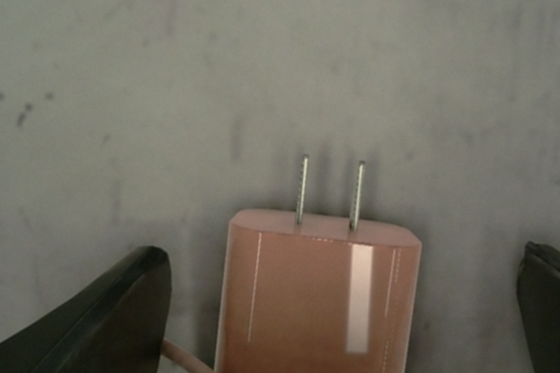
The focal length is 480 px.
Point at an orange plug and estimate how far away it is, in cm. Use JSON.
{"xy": [336, 339], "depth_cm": 9.9}
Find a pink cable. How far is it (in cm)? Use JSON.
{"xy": [198, 371], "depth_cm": 9.6}
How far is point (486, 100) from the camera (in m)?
0.122
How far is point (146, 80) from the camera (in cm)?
12.1
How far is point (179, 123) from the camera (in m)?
0.122
